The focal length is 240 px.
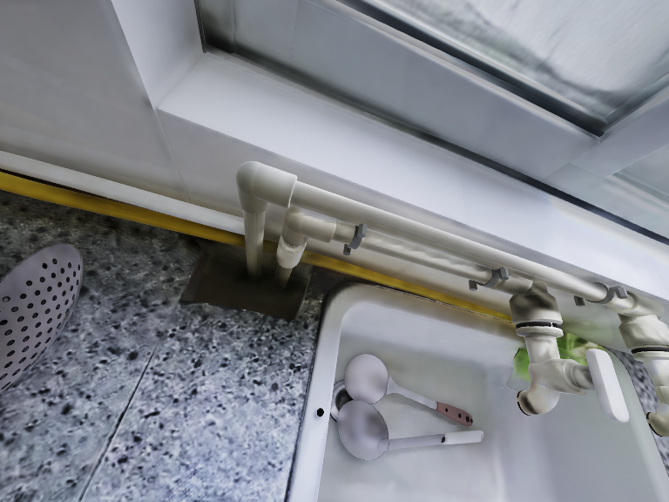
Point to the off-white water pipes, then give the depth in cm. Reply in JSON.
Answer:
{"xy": [412, 245], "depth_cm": 23.1}

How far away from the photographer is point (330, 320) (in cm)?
33.1

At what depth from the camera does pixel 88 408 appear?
0.747 ft

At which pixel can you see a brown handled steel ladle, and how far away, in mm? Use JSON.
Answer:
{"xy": [369, 382], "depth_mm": 444}

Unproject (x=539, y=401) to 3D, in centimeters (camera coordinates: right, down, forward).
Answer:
(19.2, 14.1, 22.3)

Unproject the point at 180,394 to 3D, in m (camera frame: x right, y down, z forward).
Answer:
(-0.163, 0.151, 0.252)

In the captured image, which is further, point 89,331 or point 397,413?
point 397,413

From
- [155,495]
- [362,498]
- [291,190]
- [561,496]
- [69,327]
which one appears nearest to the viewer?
[291,190]

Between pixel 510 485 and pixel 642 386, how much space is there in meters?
0.318

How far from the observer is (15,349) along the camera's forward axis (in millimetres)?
219

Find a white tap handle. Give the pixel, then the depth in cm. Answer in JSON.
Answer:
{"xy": [617, 407], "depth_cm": 17.9}

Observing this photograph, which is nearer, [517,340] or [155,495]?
[155,495]

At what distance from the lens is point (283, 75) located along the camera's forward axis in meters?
0.236

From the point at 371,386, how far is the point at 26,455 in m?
0.415

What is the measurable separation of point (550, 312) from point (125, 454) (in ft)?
1.402

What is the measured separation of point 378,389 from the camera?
440mm

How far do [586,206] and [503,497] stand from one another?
0.568 meters

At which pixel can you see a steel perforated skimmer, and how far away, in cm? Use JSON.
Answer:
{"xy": [34, 267], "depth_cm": 24.6}

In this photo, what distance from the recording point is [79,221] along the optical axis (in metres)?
0.292

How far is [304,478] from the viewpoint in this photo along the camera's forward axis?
0.252 m

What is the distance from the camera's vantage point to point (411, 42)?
0.204m
